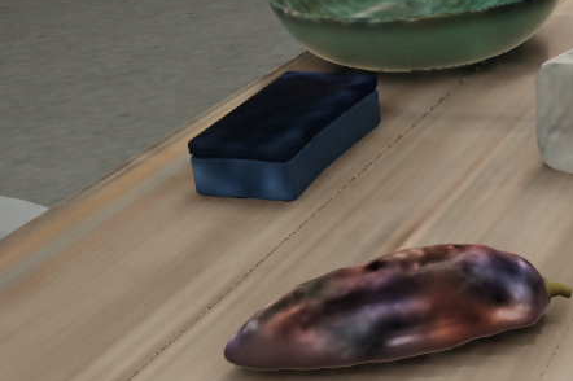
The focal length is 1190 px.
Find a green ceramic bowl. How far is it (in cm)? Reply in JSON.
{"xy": [427, 27], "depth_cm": 73.1}
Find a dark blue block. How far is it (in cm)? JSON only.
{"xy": [298, 127], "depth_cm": 61.8}
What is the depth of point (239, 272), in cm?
53.8
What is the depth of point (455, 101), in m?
0.73
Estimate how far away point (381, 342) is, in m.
0.44
